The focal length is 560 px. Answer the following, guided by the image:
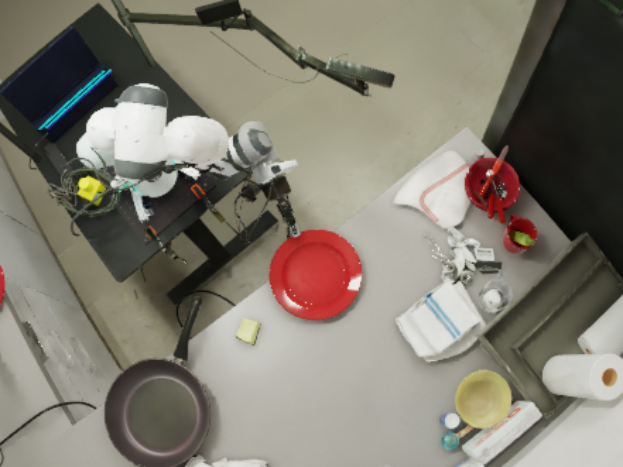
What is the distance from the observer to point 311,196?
2629 mm

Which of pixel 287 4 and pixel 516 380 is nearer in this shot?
pixel 516 380

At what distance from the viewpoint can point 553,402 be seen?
1.365m

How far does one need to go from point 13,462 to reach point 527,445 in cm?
148.4

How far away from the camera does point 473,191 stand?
1.581 m

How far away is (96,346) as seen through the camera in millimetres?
2265

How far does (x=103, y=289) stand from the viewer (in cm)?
256.6

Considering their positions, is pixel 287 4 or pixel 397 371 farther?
pixel 287 4

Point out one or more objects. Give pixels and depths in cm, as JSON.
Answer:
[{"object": "drawer", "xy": [75, 373], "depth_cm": 183.4}, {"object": "red plate", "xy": [305, 282], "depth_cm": 156.6}, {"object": "white red striped towel", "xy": [430, 188], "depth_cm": 159.9}]

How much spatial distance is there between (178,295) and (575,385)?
5.808 ft

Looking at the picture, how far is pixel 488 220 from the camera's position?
1.583m

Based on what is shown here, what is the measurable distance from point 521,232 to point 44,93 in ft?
5.281

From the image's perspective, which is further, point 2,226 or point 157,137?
point 2,226

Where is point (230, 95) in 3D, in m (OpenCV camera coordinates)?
(-0.412, -0.718, 2.824)

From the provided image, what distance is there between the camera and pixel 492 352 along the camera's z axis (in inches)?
54.06

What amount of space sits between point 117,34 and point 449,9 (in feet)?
6.007

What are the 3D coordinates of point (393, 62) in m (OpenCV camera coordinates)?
(0.436, -0.886, 2.815)

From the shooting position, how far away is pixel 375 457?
1415mm
